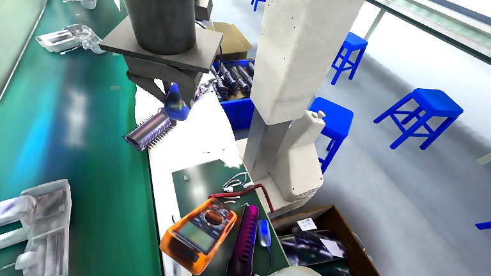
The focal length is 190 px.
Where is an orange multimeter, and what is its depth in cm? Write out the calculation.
Pixel: (195, 229)
Opposite edges: (180, 219), (218, 247)
Size in pixels = sqrt((218 - 180)^2 + (247 - 219)^2) = 47 px
True size ≈ 8.7 cm
Distance = focal length * true size / size in pixels = 190 * 8.7 / 47 = 35.2 cm
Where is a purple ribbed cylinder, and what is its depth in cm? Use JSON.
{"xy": [242, 240], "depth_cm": 43.7}
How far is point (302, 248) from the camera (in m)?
0.92
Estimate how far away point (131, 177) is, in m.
0.56
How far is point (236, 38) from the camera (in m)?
1.82
